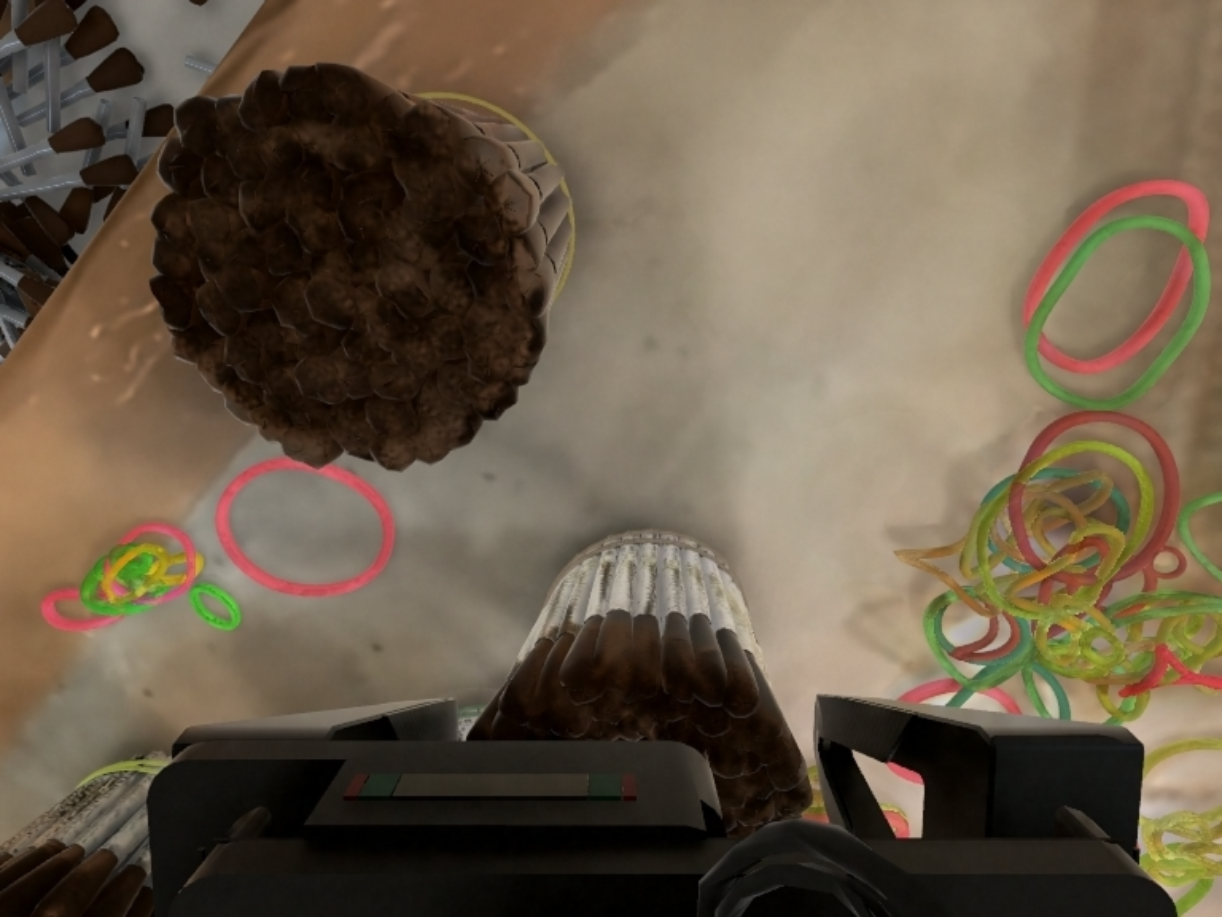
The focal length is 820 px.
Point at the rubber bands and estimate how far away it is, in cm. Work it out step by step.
Location: (108, 604)
Opposite edges: (101, 557), (142, 611)
Span in the image = √((142 − 101)² + (611 − 557)²) = 68 px
True span ≈ 1.7 cm
Distance = focal length × true span / span in the image = 820 × 1.7 / 68 = 20.5 cm
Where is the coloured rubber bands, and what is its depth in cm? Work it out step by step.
Location: (1050, 655)
Opposite edges: (924, 628), (1167, 546)
Span in the image = √((1167 − 924)² + (628 − 546)²) = 256 px
True span ≈ 6.1 cm
Distance = focal length × true span / span in the image = 820 × 6.1 / 256 = 19.5 cm
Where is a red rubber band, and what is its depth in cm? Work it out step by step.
Location: (361, 487)
Opposite edges: (216, 512), (392, 544)
Span in the image = √((392 − 216)² + (544 − 512)²) = 179 px
True span ≈ 4.3 cm
Distance = focal length × true span / span in the image = 820 × 4.3 / 179 = 19.7 cm
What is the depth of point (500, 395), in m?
0.133
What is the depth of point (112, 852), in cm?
19.6
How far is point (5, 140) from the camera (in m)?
0.328
